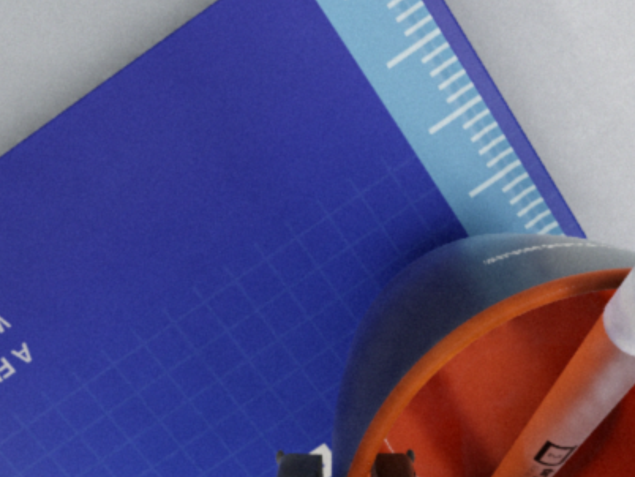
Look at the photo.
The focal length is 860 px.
Question: Let me know whether the spot at pixel (416, 446) is farther from the camera than 0.08 metres. Reply YES or NO.
Answer: YES

Question: Find the depth of the spot at pixel (67, 223).
Answer: 0.224 metres

Question: Please determine how far apart the spot at pixel (450, 89) and the spot at pixel (204, 35) are.
Answer: 0.064 metres

